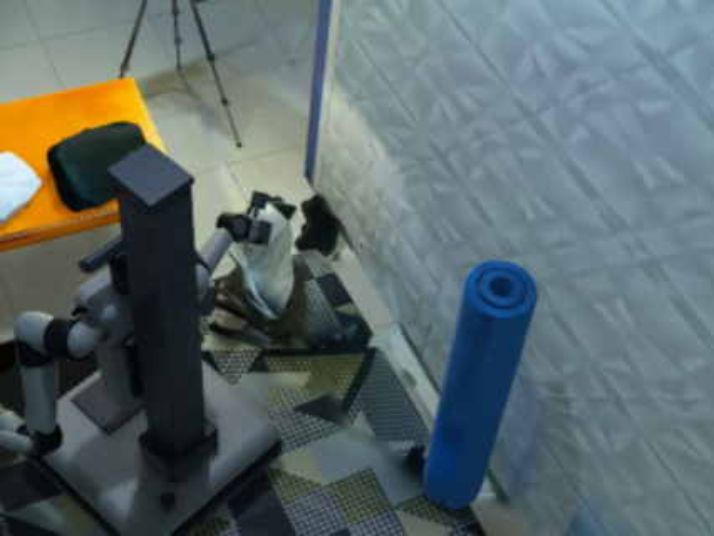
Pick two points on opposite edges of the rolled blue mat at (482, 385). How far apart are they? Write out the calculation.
Actual span ~ 16.2 cm
Edge pixels: (444, 374), (509, 394)
Span in the image = sqrt((509 - 444)**2 + (394 - 374)**2) = 68 px
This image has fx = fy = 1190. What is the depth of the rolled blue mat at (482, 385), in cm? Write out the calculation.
Depth = focal length * actual span / span in the image = 1190 * 16.2 / 68 = 283.5 cm
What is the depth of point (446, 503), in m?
3.183
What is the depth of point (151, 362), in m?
2.632
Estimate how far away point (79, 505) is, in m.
3.002
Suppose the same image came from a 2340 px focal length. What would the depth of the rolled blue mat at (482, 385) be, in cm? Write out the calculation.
Depth = focal length * actual span / span in the image = 2340 * 16.2 / 68 = 557.5 cm
